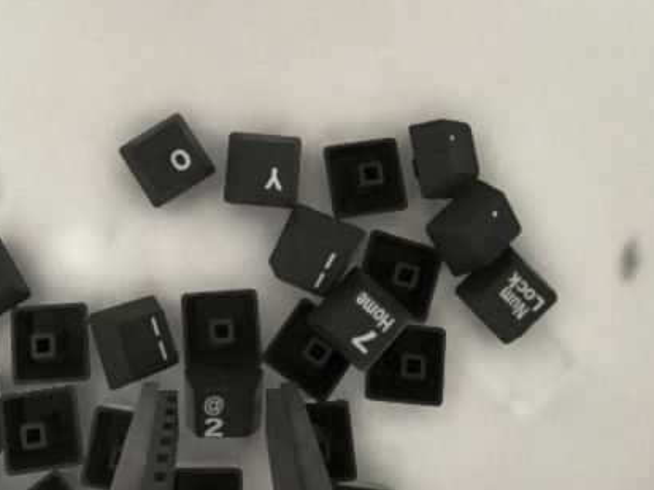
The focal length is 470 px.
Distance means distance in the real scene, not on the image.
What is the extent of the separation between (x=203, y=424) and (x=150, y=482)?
0.032 metres

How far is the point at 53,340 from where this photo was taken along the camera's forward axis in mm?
96

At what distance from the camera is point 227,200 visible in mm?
115

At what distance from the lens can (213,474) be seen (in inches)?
4.38

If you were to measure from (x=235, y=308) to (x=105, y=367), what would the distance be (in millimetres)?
34

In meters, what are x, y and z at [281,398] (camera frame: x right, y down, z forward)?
(-0.010, 0.032, 0.097)

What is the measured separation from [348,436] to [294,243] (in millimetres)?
47

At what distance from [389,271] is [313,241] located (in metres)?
0.021

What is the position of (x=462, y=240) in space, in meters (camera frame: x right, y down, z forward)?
(0.029, -0.001, 0.120)

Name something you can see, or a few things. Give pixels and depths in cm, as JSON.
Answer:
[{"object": "loose black keycap", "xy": [365, 305], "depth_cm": 11.2}]

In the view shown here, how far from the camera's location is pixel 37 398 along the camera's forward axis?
0.338 feet

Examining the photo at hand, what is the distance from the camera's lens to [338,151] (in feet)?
0.404

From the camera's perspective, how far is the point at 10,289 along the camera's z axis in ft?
0.313

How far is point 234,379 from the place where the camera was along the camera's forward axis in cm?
10.4

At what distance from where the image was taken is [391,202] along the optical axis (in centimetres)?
12.6
